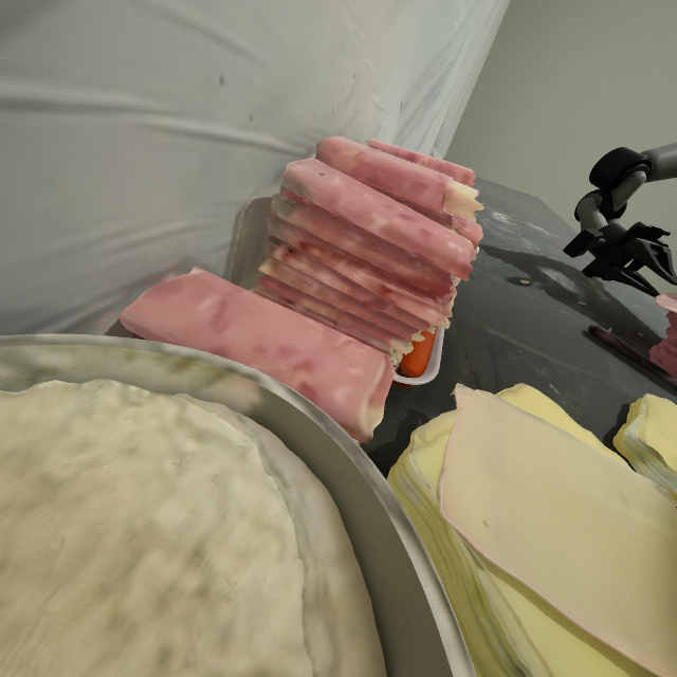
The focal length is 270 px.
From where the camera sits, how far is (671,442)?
243 mm

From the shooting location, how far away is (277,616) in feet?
0.213

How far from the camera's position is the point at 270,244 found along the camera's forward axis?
20.2 centimetres

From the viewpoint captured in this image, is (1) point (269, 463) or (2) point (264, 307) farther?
(2) point (264, 307)

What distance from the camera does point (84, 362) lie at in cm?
8.3

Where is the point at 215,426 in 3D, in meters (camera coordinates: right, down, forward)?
(-0.039, 0.028, 0.088)

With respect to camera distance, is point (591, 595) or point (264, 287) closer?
point (591, 595)

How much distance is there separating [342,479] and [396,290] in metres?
0.131

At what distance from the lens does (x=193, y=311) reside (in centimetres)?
12.9

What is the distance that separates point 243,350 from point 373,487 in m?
0.081

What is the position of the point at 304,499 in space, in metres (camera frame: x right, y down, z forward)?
(-0.010, 0.049, 0.083)

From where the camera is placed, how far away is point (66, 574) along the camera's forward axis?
2.41 inches

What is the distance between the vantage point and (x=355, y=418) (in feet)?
0.389

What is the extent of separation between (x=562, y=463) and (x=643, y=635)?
0.074 metres

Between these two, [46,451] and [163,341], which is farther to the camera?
[163,341]

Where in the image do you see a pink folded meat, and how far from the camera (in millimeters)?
[398, 170], 199 millimeters

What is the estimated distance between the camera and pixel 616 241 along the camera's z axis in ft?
1.518

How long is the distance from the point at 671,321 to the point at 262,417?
0.571 meters
